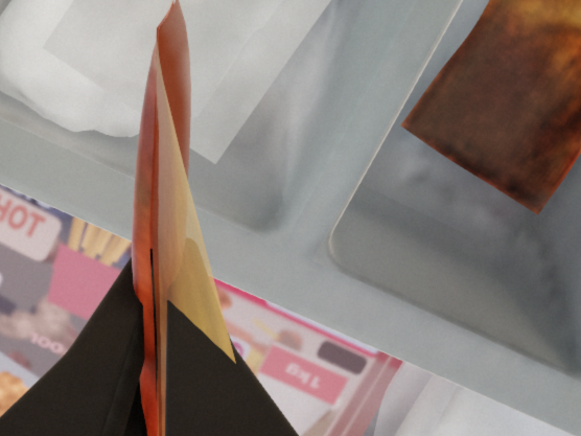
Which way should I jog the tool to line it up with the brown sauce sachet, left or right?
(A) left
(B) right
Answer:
B
